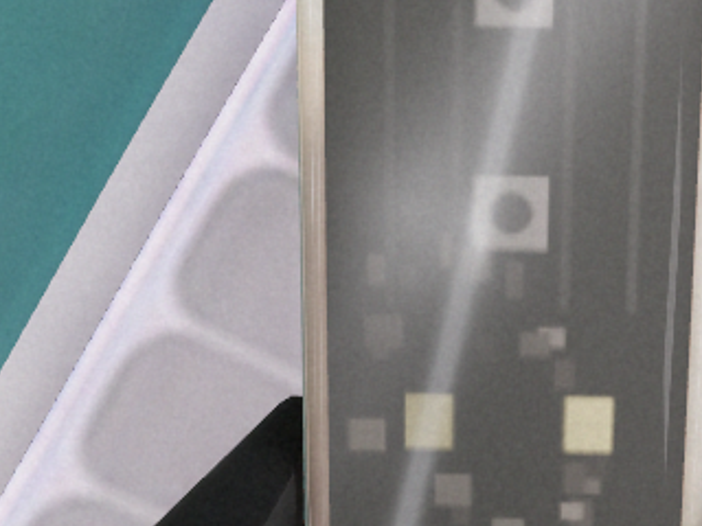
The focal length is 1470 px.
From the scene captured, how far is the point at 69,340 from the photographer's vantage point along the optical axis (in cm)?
21.0

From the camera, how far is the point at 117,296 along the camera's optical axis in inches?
8.14

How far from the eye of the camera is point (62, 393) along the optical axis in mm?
209

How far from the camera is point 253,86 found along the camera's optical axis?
201 millimetres

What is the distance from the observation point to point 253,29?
0.663 ft

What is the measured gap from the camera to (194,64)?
0.203 metres

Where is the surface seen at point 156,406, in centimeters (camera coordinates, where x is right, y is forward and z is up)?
(-2.7, 21.1, -2.0)

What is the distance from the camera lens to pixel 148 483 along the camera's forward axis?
0.213 metres

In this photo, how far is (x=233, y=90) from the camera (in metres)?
0.201

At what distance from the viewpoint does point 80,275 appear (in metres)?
0.208
